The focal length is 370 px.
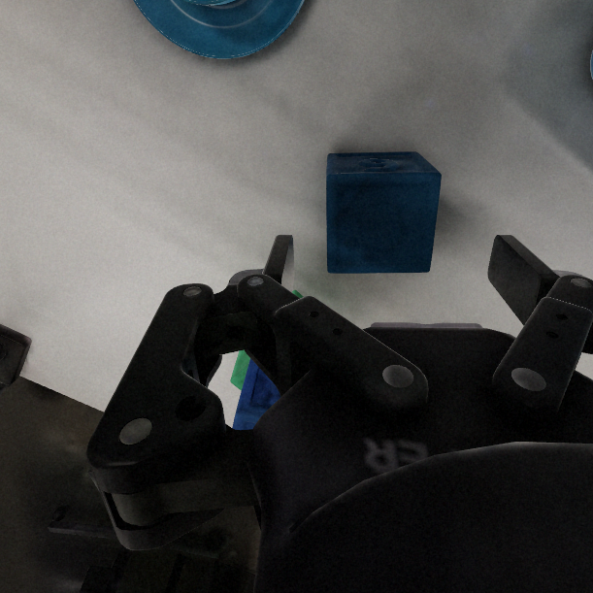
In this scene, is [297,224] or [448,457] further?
[297,224]

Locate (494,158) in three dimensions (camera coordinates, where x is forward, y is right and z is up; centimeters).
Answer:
(20.2, 12.1, 8.6)

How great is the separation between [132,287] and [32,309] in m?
0.08

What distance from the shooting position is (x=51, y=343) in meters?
0.32

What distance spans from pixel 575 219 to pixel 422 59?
143 mm

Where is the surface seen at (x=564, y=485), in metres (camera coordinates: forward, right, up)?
(0.036, 0.025, -0.017)

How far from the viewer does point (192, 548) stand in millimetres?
1788

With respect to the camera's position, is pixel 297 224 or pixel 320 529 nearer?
pixel 320 529

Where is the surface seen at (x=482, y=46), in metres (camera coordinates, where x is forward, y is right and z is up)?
(0.170, 0.101, 0.137)

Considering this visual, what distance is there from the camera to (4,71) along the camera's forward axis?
0.20 metres

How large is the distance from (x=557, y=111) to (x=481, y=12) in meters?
0.07

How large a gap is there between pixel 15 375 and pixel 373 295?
11.58 inches

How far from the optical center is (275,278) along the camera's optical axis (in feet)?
0.41

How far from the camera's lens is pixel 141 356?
9.1 cm

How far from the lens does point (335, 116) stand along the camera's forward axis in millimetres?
198

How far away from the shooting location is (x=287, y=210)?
0.23 meters

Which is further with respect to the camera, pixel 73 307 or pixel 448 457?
pixel 73 307

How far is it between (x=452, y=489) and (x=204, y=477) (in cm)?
5.0

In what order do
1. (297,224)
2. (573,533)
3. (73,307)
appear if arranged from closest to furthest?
1. (573,533)
2. (297,224)
3. (73,307)

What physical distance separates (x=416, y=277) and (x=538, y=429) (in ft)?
0.62

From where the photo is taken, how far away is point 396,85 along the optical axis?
0.18 meters

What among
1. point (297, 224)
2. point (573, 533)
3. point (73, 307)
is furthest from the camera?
point (73, 307)

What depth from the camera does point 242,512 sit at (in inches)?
71.60
